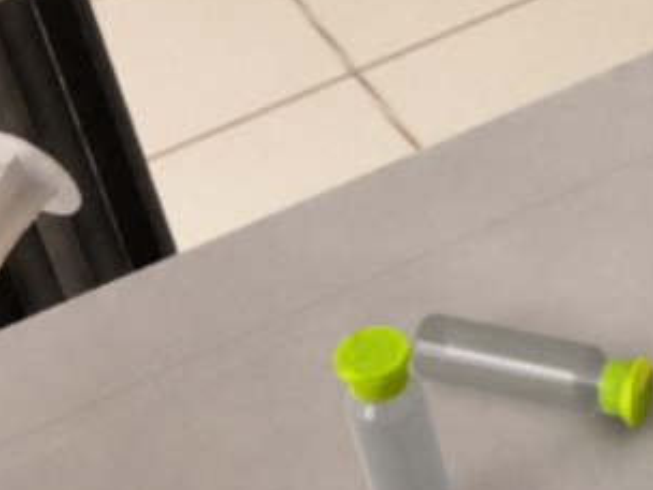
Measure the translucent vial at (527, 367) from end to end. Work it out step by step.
True size ≈ 5.8 cm
Opposite edges: (412, 341), (620, 388)
Apparent size = sqrt((620 - 412)^2 + (388 - 341)^2) = 213 px
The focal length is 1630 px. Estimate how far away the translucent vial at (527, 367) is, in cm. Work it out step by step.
Distance = focal length * true size / apparent size = 1630 * 5.8 / 213 = 44.4 cm
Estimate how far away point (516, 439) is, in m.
0.422
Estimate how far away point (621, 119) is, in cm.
53.4
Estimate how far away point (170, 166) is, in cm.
185.0
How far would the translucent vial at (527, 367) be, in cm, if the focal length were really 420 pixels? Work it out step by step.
Distance = focal length * true size / apparent size = 420 * 5.8 / 213 = 11.4 cm
